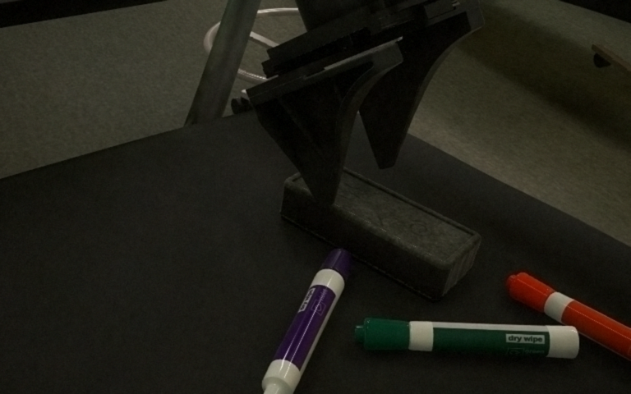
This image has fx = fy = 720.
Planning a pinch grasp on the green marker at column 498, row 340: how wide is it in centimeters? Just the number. 1.6
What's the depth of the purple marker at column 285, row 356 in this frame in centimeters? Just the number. 36.0
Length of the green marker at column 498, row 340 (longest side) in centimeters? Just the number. 9.2
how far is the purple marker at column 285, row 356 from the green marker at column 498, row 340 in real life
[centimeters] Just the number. 11.8
